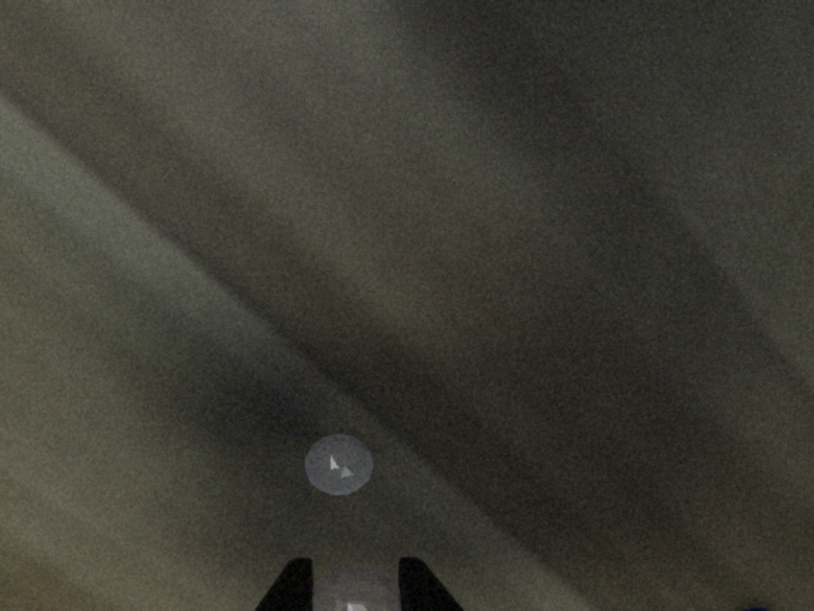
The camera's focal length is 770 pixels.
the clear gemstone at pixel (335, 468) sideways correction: 3 mm left
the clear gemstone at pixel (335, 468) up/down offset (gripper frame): 6 mm up
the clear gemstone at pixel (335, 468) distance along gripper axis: 23 mm
